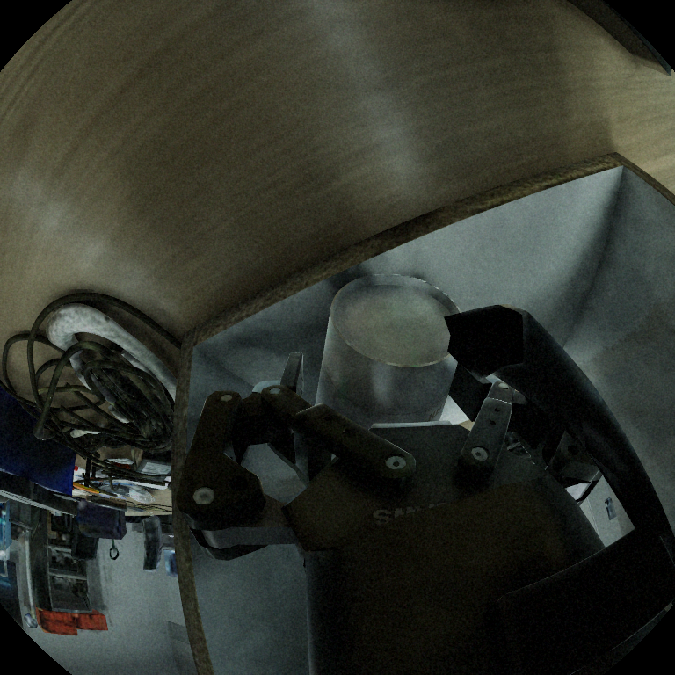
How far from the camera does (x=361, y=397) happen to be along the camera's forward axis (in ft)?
0.391

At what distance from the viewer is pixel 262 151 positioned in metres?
0.099

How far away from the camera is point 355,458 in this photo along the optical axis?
0.075m

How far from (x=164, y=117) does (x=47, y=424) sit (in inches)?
13.64

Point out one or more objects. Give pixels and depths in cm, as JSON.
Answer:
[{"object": "tangled black cables", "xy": [119, 387], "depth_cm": 16.2}]

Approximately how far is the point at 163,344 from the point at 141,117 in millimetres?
141

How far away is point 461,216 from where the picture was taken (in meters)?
0.126

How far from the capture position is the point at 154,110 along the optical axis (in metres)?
0.073

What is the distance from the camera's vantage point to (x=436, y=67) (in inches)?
3.07

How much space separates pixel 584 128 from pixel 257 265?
206mm

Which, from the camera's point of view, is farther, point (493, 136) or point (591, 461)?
point (493, 136)

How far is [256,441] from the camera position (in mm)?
110

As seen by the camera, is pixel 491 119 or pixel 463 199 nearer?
pixel 491 119

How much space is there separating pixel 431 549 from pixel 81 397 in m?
0.279

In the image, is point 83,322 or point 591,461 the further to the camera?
point 83,322

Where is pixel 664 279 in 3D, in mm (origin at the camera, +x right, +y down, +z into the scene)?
(206, -36, 101)

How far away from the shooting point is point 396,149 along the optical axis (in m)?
0.108

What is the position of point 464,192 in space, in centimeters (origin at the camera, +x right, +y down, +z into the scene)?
(6.5, -7.4, 13.0)
